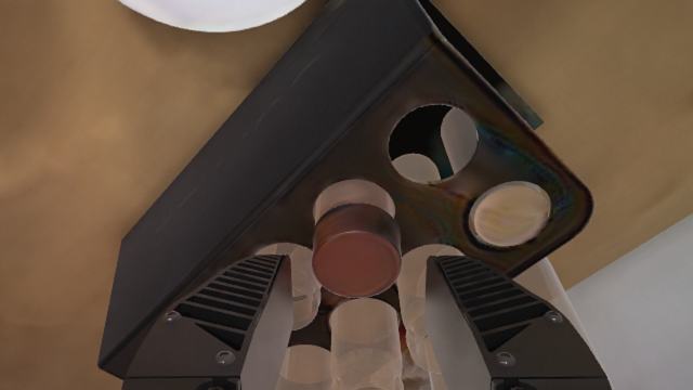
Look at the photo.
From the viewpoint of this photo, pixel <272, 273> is 13.9 centimetres away.
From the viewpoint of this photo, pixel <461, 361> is 12.0 centimetres away.
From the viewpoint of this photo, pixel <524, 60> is 24.2 centimetres away.
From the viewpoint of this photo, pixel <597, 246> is 30.5 centimetres away.
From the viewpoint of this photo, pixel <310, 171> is 18.0 centimetres away.
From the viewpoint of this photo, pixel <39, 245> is 30.2 centimetres away.
